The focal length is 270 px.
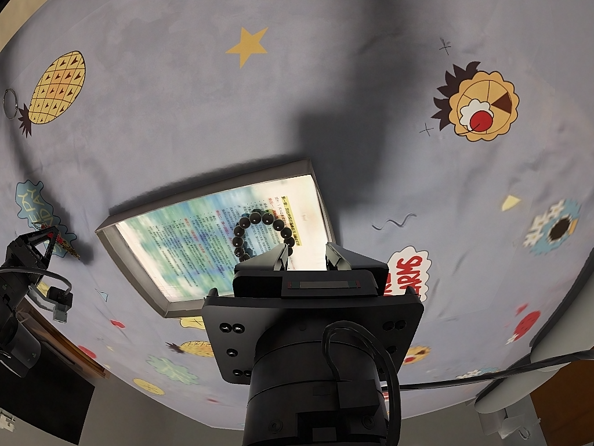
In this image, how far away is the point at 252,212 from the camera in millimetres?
304

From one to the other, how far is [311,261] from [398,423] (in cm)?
31.4

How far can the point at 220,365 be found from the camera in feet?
0.416

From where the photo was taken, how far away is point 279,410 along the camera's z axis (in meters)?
0.072

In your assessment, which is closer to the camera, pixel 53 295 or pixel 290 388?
pixel 290 388

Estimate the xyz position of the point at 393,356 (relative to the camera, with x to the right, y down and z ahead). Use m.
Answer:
(0.051, 0.071, 0.124)

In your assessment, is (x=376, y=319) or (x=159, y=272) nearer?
(x=376, y=319)

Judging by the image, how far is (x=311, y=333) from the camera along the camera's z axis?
100 millimetres

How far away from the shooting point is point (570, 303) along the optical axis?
0.412 metres

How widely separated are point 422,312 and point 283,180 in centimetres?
20.8

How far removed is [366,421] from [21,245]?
0.439m

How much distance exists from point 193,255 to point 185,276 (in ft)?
0.159

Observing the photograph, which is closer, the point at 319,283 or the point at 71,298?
the point at 319,283

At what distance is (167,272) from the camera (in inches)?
14.51

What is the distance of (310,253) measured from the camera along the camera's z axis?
34.7cm

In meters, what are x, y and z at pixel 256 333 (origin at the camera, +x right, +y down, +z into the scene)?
(-0.018, 0.051, 0.115)

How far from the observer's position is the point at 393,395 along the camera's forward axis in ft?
0.147
